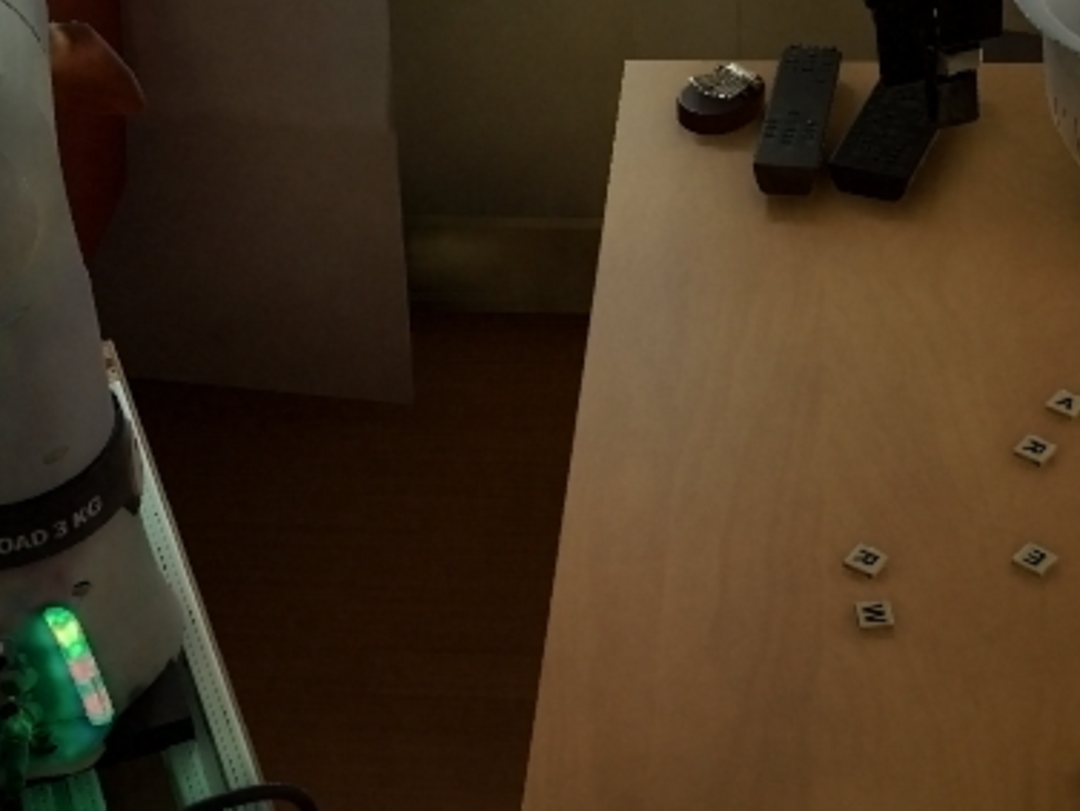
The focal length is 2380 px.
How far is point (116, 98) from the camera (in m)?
1.81
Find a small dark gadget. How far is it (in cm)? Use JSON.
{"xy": [717, 98], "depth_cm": 168.2}
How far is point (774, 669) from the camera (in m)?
1.25
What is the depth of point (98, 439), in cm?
111.7
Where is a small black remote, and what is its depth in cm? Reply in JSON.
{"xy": [797, 130], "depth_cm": 162.6}
